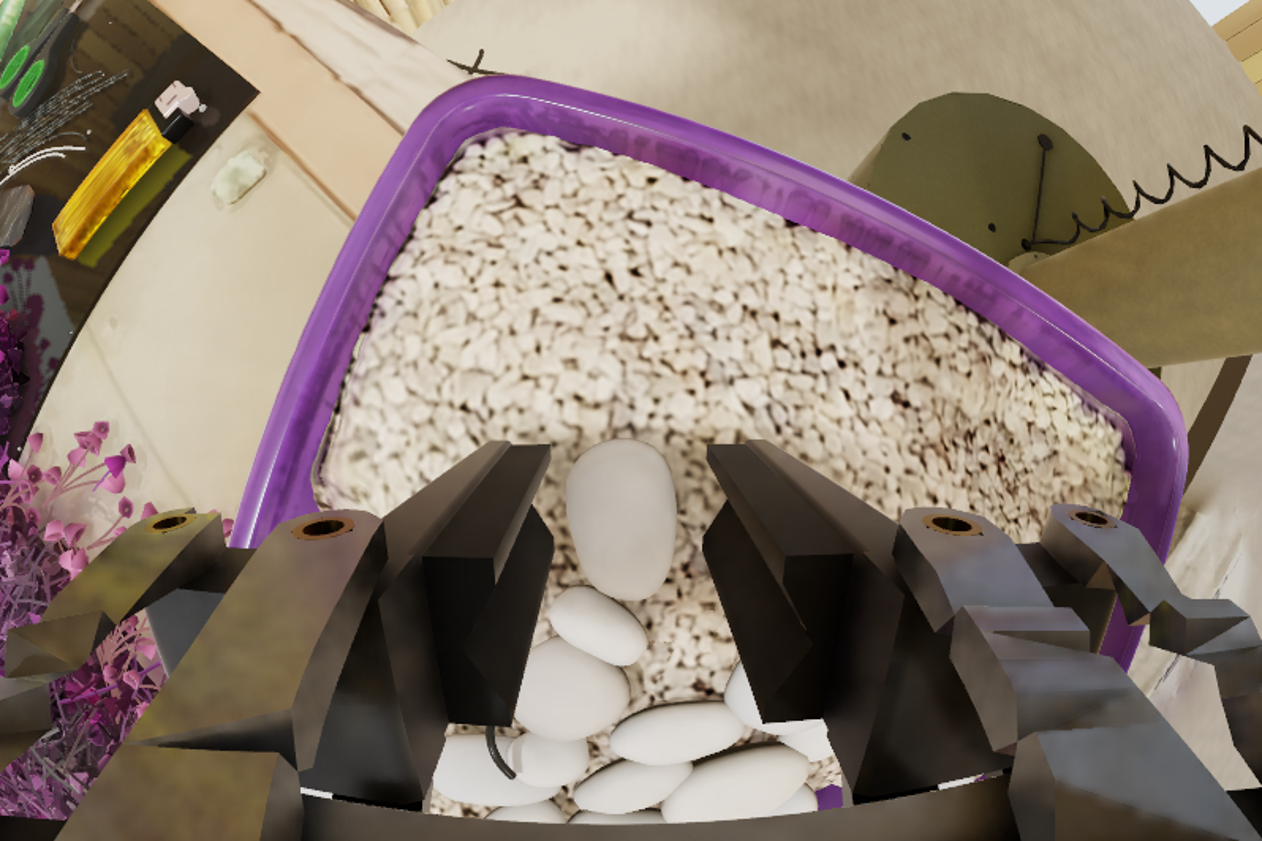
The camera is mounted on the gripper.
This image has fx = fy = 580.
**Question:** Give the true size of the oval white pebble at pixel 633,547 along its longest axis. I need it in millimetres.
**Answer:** 32 mm

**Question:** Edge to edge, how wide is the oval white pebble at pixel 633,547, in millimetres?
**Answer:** 21 mm

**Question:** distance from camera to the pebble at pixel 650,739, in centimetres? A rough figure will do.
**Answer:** 12 cm

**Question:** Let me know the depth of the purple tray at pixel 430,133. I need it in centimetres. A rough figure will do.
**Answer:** 11 cm

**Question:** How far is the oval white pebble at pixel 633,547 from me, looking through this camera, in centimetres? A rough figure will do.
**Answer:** 11 cm

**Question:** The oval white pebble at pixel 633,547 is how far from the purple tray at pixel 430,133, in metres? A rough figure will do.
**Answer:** 0.10 m

